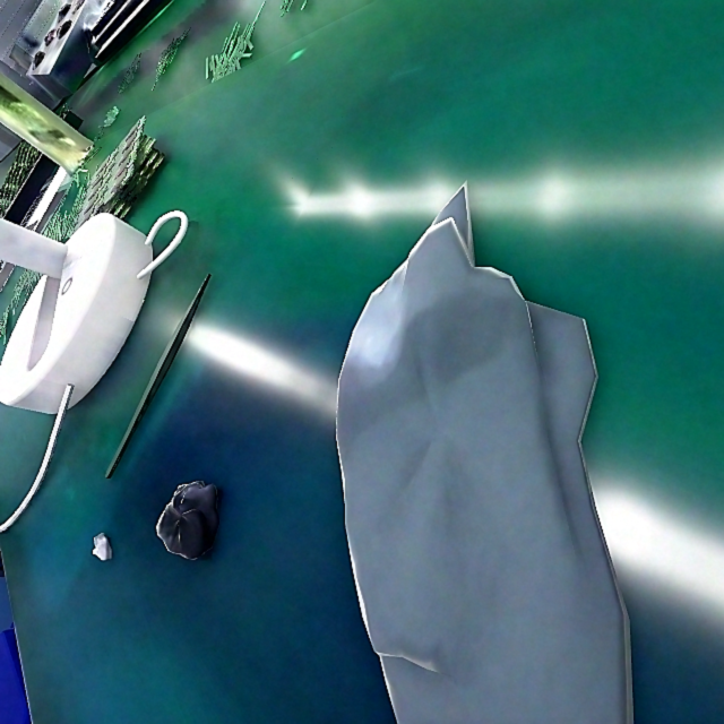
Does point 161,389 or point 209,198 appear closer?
point 161,389

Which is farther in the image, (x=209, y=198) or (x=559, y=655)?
(x=209, y=198)

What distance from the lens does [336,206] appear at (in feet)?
0.55

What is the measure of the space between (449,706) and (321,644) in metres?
0.04

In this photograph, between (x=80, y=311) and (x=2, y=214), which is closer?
(x=80, y=311)

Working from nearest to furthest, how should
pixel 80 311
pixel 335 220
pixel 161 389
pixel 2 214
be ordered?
1. pixel 335 220
2. pixel 161 389
3. pixel 80 311
4. pixel 2 214

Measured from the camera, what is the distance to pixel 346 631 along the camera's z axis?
0.322 feet

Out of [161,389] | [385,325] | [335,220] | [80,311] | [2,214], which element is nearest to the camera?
[385,325]

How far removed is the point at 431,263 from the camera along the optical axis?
0.351 ft

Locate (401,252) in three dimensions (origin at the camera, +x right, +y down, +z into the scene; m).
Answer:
(0.014, -0.040, 0.136)

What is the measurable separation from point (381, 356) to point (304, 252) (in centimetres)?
8.1

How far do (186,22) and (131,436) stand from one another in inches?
28.59

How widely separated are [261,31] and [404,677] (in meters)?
0.48

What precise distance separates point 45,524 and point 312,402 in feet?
0.68

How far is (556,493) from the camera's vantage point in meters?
0.07

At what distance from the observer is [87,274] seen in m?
0.24

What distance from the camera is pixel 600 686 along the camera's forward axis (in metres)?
0.07

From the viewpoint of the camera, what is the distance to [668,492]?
0.07 m

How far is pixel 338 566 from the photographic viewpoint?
10.6cm

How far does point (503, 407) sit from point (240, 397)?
112mm

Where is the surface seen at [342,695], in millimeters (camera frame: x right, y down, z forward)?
(-5, 83, 93)

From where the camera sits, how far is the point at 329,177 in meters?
0.18

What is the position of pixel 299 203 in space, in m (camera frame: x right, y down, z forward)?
(-0.032, -0.080, 0.188)
